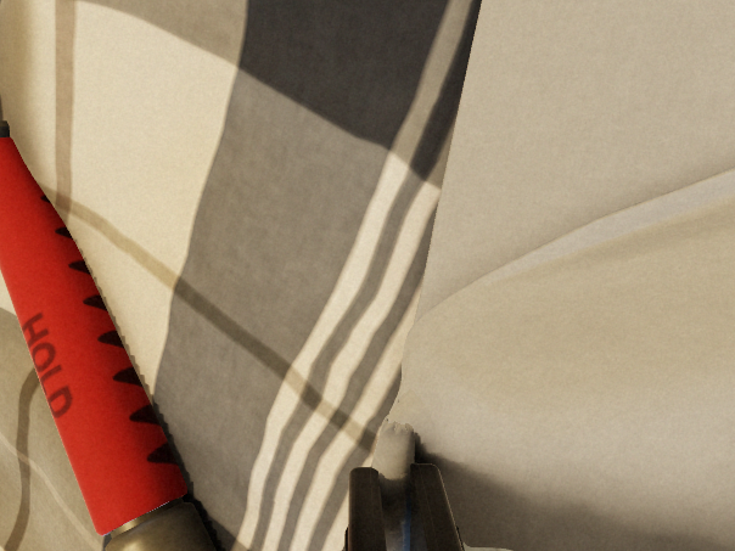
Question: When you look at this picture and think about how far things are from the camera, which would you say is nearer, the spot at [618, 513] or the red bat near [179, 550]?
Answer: spot at [618, 513]

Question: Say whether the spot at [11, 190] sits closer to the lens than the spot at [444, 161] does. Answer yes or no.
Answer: no

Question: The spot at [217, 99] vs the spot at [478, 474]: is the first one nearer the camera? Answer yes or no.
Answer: no

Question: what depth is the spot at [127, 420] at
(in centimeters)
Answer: 21.8

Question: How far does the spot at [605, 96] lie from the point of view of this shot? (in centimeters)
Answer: 11.5

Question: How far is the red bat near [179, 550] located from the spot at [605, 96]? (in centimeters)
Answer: 19.6

